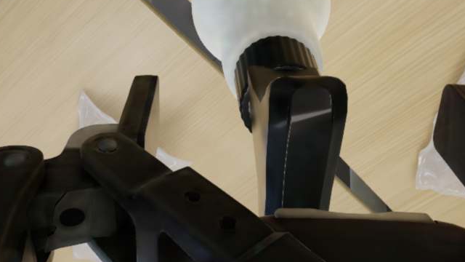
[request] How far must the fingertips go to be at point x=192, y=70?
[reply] 24.1 centimeters
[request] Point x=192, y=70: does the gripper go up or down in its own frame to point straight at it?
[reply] down
